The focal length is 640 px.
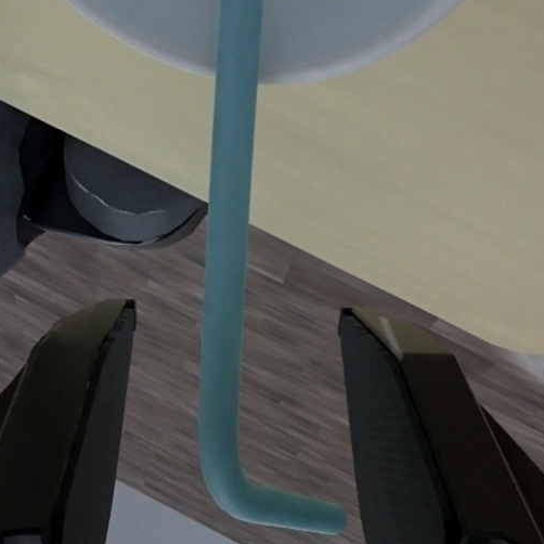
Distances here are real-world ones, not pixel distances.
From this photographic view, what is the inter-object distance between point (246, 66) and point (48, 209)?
0.326 meters

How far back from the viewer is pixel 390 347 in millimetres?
83

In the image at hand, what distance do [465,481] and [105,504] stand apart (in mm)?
46

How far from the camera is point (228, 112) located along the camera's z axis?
0.109 m

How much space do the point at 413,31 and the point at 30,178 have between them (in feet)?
1.115

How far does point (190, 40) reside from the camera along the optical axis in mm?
120

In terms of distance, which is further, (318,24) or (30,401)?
(318,24)

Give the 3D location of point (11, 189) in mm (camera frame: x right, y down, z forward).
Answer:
(-152, -48, 371)

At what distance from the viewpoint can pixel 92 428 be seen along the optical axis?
0.229 feet

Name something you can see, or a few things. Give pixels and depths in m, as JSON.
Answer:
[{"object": "teal bent straw", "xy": [220, 325], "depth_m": 0.114}]

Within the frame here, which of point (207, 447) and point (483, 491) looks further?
point (207, 447)

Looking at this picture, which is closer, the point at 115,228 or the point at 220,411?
the point at 220,411

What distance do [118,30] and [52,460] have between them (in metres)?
0.085

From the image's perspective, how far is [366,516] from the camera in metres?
0.088

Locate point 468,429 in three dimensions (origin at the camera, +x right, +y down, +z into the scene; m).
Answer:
(0.021, 0.017, 0.069)

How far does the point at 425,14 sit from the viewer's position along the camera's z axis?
9.4 centimetres

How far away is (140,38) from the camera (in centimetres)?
11.8

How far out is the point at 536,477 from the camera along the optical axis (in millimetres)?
73
